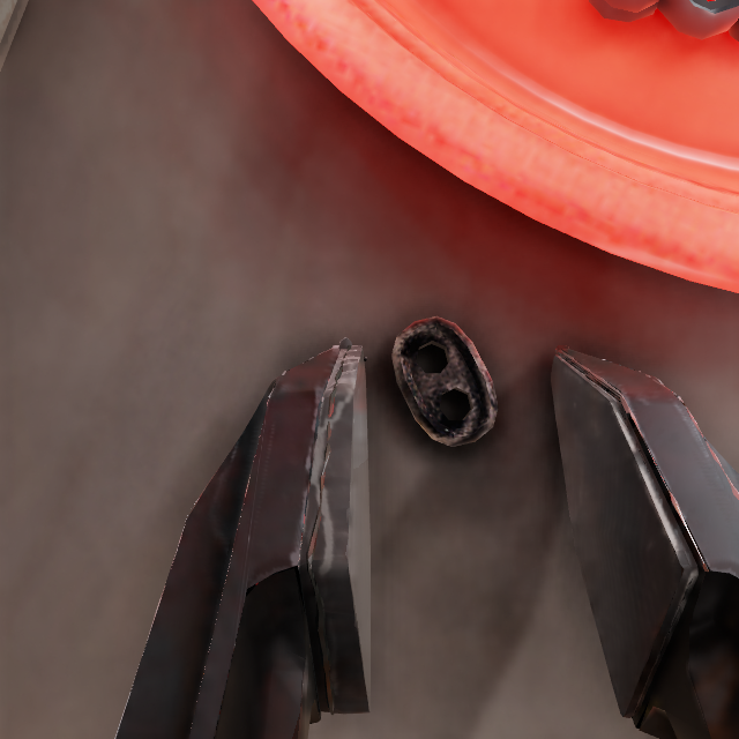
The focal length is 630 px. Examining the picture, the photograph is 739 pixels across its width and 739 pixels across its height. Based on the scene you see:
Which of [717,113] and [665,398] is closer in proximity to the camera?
[665,398]

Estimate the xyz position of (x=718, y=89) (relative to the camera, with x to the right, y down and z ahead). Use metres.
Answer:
(0.060, -0.048, 0.108)

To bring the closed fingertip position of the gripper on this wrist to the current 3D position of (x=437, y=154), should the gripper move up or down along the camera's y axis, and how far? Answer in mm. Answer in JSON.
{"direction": "up", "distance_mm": 27}

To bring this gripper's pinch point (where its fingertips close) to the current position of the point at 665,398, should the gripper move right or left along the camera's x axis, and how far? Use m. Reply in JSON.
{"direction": "right", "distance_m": 0.021}

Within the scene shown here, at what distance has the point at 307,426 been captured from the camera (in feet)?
0.232

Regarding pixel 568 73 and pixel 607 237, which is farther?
pixel 568 73

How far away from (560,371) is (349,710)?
5.6 centimetres

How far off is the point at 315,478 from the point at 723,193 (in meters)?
0.067

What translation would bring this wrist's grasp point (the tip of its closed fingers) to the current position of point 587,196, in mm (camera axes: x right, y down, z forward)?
(14, -20, -25)

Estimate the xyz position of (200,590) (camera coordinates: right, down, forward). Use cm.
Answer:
(-1.6, 2.1, 6.1)

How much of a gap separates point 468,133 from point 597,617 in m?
0.064

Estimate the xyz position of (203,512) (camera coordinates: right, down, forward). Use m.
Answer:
(-0.018, 0.016, 0.070)

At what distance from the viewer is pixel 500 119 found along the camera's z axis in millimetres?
83

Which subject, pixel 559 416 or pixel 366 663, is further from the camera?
pixel 559 416

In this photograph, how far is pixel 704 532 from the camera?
0.188 ft

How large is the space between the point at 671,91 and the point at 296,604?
0.103 metres

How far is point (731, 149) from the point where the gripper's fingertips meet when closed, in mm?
59

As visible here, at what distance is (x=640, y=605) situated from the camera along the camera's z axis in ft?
0.213

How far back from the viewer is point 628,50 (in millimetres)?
109

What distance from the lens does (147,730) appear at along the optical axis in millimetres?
51

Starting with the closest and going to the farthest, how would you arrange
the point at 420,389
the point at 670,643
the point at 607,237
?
the point at 670,643 < the point at 607,237 < the point at 420,389

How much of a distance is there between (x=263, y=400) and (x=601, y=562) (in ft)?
0.153

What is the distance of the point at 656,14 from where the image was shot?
110 millimetres

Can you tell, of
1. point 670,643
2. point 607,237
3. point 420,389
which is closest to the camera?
point 670,643

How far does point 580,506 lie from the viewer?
8.7 cm

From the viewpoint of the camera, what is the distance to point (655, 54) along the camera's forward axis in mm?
109

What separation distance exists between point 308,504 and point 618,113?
88 mm
